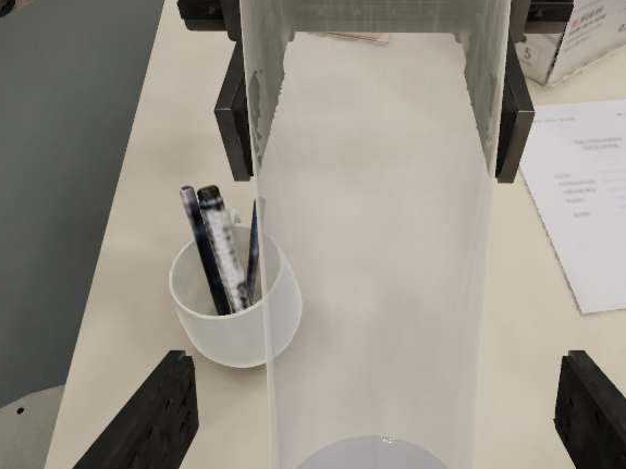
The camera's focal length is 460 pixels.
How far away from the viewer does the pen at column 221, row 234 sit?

0.359 meters

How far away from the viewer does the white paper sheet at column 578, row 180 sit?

0.492 meters

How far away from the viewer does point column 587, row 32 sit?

0.556 meters

